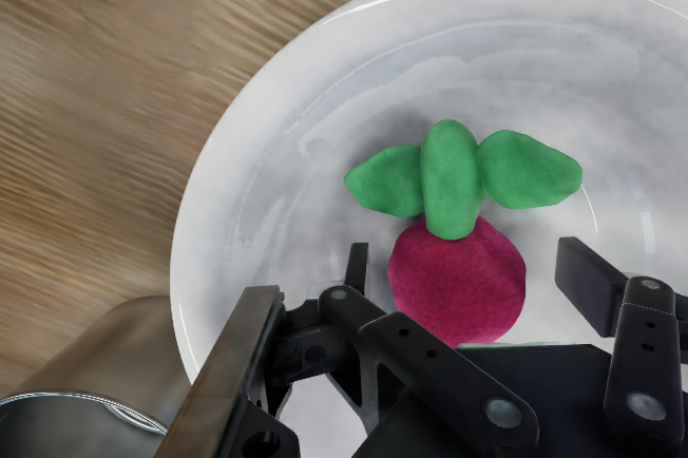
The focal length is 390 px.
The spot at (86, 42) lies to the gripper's left.
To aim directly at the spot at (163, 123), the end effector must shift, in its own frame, up.
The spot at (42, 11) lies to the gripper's left.
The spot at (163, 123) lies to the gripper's left.
